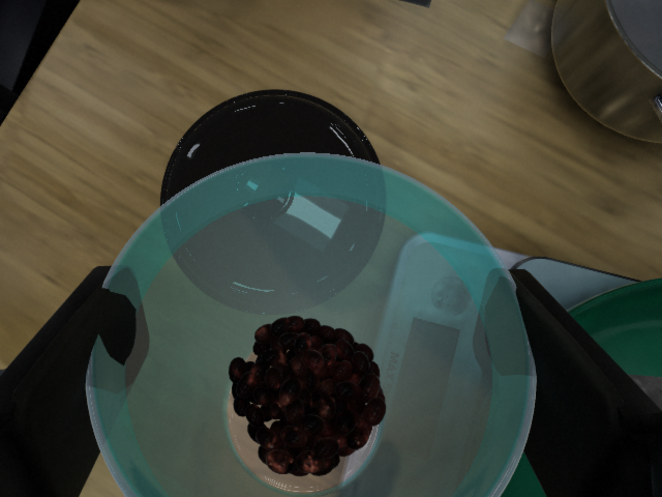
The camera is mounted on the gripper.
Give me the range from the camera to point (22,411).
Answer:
Around 4.8 cm.
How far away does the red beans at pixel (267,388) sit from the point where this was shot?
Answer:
13.2 cm, roughly.
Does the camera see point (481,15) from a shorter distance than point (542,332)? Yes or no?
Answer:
no
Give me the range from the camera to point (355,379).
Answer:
About 13.3 cm.
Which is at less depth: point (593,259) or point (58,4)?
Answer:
Going with point (593,259).
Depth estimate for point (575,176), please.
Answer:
It's about 22.4 cm away.
